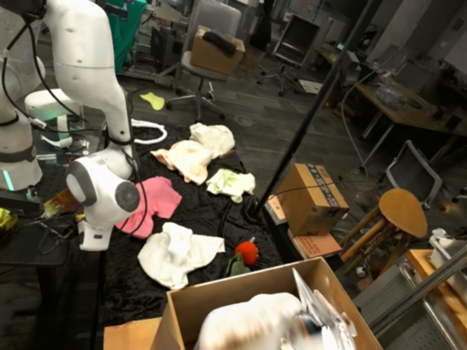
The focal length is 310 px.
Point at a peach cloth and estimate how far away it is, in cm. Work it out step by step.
Position in the image: (192, 164)
Opposite edges: (174, 170), (196, 142)
Span in the image = √((196 − 174)² + (170 − 142)²) = 36 px
Physical span ≈ 15.9 cm
Depth = focal length × physical span ÷ span in the image = 310 × 15.9 ÷ 36 = 136.9 cm
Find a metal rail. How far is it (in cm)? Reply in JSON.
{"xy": [430, 280], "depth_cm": 109.9}
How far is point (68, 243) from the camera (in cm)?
91.2
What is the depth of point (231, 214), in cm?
119.8
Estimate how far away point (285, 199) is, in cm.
178.5
